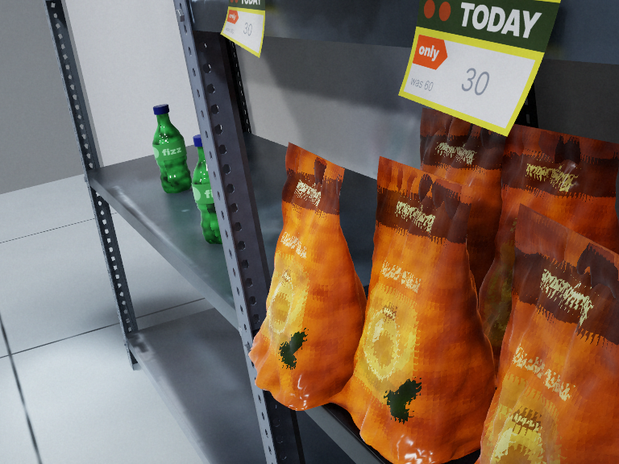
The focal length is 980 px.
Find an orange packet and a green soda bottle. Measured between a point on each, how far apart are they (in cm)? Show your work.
Orange packet: pixel (557, 270), depth: about 61.2 cm
Green soda bottle: pixel (172, 180), depth: about 180.5 cm
Difference across the image: about 38.1 cm
Depth difference = 180.5 - 61.2 = 119.3 cm
Straight-line distance = sqrt(difference across the image^2 + depth difference^2) = sqrt(38.1^2 + 119.3^2) = 125.2 cm
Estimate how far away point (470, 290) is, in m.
0.757
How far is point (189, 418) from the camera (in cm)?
181.6
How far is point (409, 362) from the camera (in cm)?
78.3
